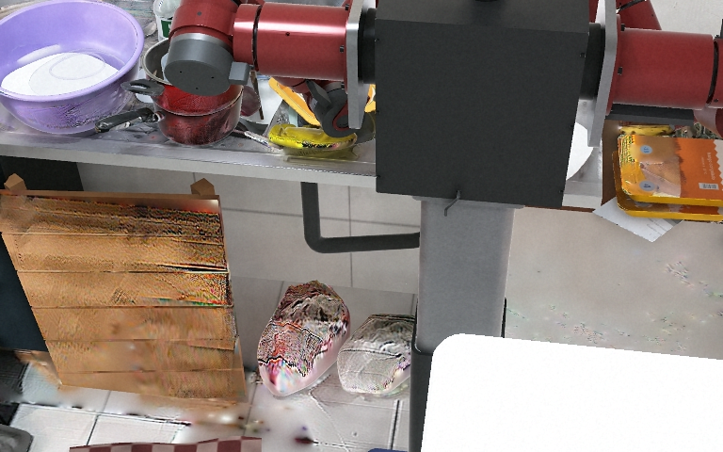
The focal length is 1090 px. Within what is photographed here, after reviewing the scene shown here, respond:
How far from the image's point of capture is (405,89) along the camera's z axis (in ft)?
5.02

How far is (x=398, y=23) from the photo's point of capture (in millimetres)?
1453

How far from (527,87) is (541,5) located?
11.1 centimetres

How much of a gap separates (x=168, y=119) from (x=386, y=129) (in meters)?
0.67

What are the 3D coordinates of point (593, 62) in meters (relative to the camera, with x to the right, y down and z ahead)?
(0.320, -0.225, 1.511)

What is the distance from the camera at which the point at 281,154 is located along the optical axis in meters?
2.14

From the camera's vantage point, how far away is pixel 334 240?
263.1 centimetres

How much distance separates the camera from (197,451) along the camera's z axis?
8.956ft

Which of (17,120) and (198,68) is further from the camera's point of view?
(17,120)

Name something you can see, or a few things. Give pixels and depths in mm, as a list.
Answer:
- red saucepan (213, 125): 2113 mm
- plastic bag (297, 320): 2738 mm
- orange food packet (649, 161): 2165 mm

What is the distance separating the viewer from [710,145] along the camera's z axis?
219.6 cm

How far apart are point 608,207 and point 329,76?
32.27 inches

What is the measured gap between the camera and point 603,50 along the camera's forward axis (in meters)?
1.46

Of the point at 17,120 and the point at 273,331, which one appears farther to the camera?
the point at 273,331

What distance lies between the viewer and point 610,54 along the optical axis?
4.737 feet

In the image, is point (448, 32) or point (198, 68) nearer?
point (448, 32)

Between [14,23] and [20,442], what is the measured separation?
3.612 ft

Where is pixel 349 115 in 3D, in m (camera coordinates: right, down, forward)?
(-0.017, -0.159, 1.575)
